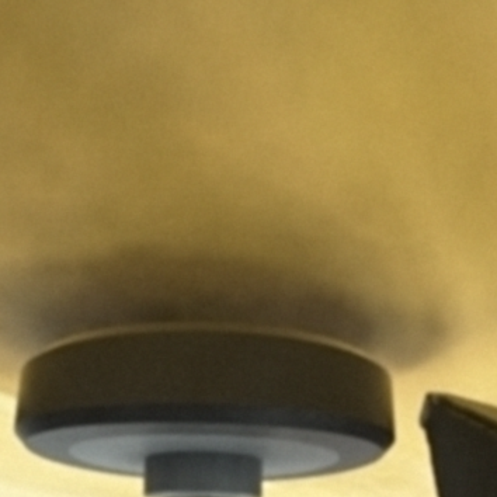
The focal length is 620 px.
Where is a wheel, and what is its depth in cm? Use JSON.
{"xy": [313, 407], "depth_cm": 5.7}
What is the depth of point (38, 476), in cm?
23.7
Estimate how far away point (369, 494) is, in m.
0.26
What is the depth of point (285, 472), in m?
0.08
